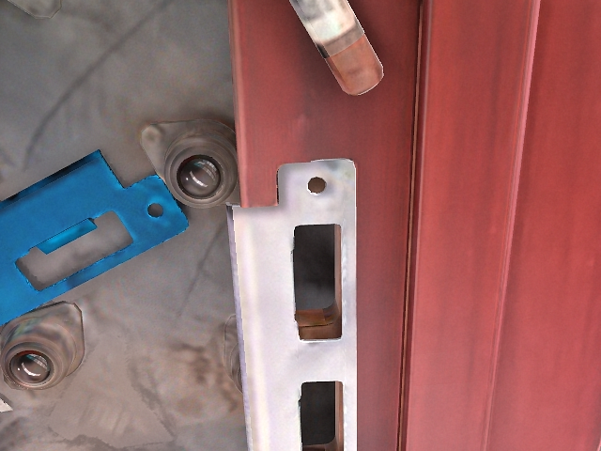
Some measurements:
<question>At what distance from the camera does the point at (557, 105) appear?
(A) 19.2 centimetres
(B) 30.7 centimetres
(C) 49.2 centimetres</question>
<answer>A</answer>
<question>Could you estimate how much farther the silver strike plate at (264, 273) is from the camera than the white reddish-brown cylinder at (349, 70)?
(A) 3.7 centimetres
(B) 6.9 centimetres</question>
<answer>A</answer>
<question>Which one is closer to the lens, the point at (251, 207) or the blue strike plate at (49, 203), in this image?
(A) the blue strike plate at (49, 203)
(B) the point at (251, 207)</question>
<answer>B</answer>
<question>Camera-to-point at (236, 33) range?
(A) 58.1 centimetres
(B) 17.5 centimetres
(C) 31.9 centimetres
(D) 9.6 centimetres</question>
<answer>B</answer>
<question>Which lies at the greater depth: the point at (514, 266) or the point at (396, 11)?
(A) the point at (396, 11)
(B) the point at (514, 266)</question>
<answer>B</answer>
